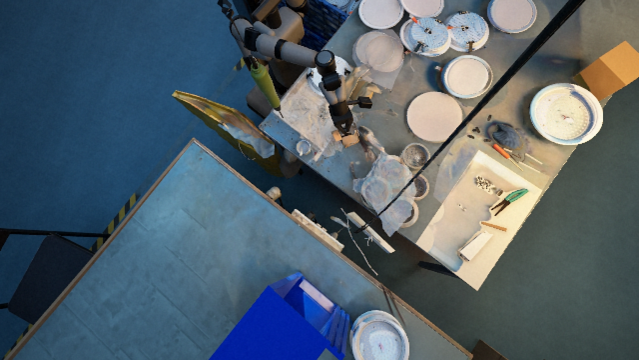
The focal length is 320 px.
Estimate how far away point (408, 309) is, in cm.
108.8
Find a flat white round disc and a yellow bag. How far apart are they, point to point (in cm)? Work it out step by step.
Flat white round disc: at (439, 121), depth ≈ 118.8 cm
Yellow bag: at (225, 117), depth ≈ 146.2 cm
Offset in the image plane ≈ 87.1 cm
Depth offset = 146.2 - 118.8 = 27.4 cm
Total distance = sqrt(offset in the image plane^2 + depth offset^2) = sqrt(87.1^2 + 27.4^2) = 91.3 cm
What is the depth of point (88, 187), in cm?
220.1
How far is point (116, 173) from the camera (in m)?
2.202
